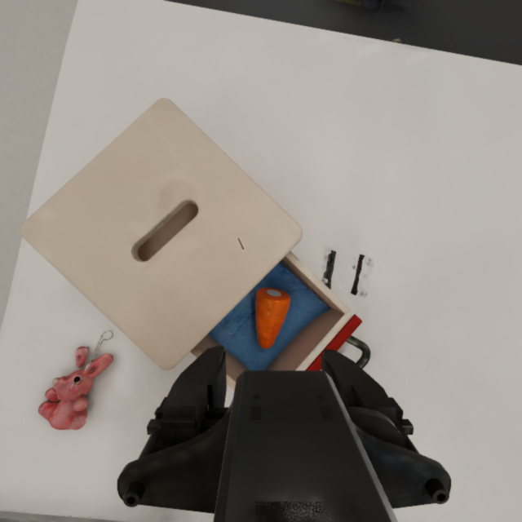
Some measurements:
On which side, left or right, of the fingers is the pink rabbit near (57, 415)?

Left

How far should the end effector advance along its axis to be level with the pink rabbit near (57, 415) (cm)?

10.0cm

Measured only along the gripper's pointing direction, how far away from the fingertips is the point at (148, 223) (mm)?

58mm

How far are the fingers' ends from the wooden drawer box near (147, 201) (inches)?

5.9in

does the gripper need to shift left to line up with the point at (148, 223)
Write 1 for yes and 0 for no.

1

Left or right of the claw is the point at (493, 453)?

Right

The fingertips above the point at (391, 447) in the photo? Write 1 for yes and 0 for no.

1

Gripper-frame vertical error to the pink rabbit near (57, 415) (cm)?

Down by 11.3cm

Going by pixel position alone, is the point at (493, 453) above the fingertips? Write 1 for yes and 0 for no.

0

